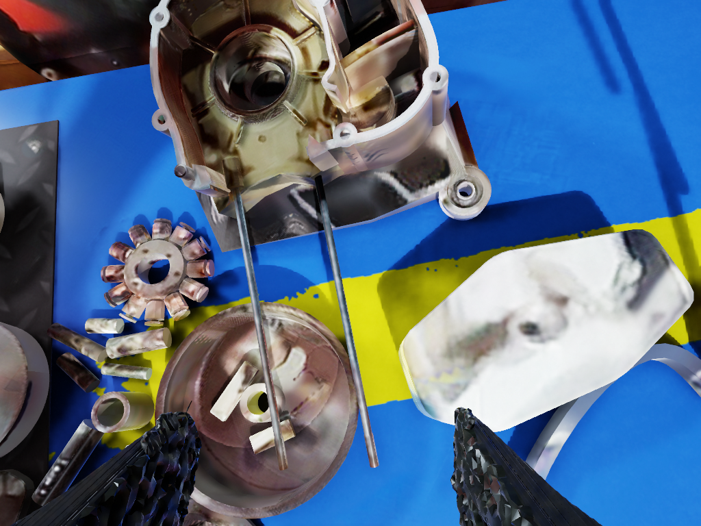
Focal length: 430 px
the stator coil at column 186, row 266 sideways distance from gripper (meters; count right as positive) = -0.13
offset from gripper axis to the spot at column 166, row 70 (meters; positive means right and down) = -0.12, -0.07
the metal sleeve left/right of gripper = left
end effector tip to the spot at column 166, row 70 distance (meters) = 0.28
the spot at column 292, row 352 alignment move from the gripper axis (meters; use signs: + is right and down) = -0.04, 0.13
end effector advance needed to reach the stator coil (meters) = 0.24
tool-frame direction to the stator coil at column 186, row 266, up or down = down
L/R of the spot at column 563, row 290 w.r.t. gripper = right
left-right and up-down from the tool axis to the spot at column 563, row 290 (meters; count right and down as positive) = 0.15, 0.06
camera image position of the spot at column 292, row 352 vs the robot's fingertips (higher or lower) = higher
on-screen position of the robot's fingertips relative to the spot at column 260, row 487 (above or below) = above
